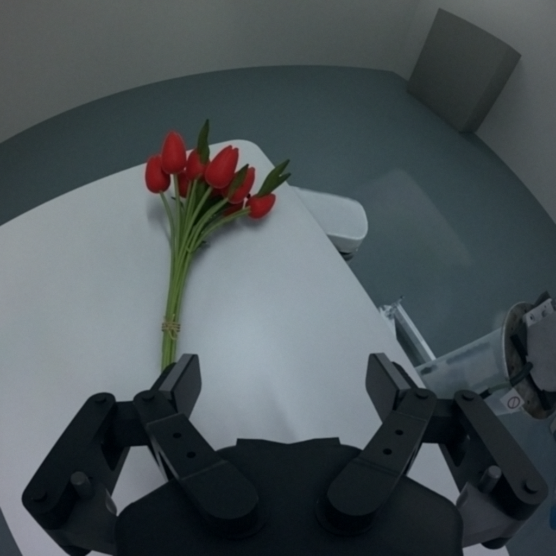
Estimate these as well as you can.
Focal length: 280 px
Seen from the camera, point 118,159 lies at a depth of 1.49 meters.
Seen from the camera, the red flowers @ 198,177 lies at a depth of 0.32 meters.
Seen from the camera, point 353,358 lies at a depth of 0.32 meters.
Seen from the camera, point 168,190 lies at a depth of 0.41 meters.
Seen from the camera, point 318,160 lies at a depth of 1.67 meters.
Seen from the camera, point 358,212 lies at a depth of 0.50 meters.
